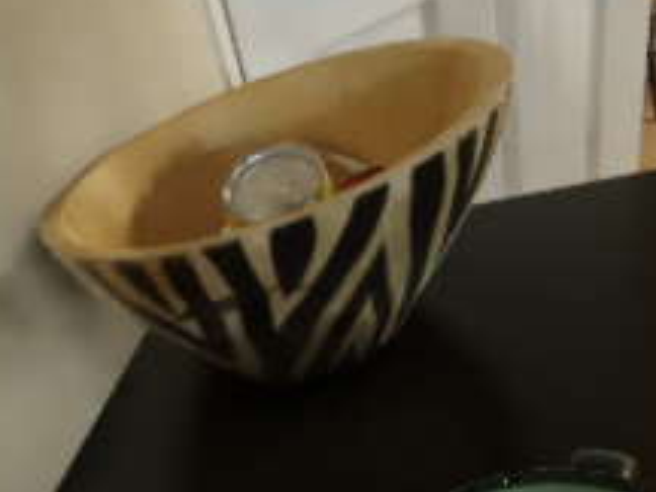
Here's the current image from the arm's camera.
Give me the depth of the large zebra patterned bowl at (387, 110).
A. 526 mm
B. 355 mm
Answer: A
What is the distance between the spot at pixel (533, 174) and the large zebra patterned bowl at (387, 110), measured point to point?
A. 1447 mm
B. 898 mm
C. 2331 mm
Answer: B
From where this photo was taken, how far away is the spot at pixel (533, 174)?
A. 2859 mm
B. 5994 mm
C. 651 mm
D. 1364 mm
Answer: D
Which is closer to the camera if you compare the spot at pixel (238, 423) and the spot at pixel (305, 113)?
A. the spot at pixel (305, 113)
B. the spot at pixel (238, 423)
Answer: B
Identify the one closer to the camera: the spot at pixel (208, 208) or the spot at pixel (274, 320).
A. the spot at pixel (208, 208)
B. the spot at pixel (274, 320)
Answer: B
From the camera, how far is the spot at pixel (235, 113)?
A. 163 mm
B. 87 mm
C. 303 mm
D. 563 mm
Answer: D
